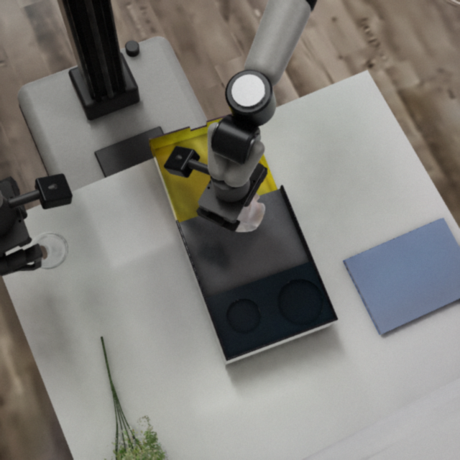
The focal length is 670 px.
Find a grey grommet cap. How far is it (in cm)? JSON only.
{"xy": [55, 246], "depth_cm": 119.9}
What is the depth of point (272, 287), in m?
1.126
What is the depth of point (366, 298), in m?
1.195
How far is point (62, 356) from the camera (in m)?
1.147
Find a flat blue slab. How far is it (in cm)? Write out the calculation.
Location: (431, 249)
Opposite edges: (394, 238), (427, 312)
Size in the image = sqrt((427 - 394)^2 + (312 - 238)^2) = 81 px
Actual size ≈ 14.5 cm
Distance = focal length * actual size / size in the image = 670 * 14.5 / 81 = 119.9 cm
